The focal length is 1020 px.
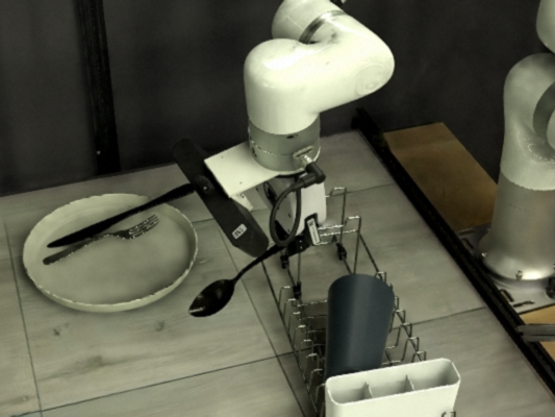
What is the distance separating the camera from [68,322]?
54.44 inches

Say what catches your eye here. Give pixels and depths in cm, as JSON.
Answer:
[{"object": "dark blue cup", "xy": [355, 322], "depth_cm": 126.3}, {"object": "wire dish rack", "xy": [284, 256], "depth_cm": 146.8}, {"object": "black utensil", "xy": [182, 192], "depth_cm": 156.7}, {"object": "black spoon", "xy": [221, 287], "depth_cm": 127.9}]

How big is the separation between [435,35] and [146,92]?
0.482m

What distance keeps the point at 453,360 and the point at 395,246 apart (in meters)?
0.237

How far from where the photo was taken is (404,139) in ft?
5.758

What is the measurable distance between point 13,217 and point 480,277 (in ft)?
2.324

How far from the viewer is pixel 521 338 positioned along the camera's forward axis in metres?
1.349

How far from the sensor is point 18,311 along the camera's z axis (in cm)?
139.9

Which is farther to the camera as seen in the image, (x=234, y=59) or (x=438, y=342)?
(x=234, y=59)

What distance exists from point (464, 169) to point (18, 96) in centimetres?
73.0

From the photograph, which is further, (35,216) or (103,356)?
(35,216)

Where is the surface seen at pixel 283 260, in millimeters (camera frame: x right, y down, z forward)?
(9, 74, 1467)

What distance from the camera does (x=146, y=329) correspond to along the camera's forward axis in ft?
4.511

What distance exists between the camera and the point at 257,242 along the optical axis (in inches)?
43.07

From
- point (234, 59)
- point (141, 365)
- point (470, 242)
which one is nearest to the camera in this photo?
point (141, 365)

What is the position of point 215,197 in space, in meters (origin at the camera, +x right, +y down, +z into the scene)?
(-0.069, -0.012, 1.125)

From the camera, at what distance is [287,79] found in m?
1.027

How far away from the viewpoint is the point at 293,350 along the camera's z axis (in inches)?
51.94
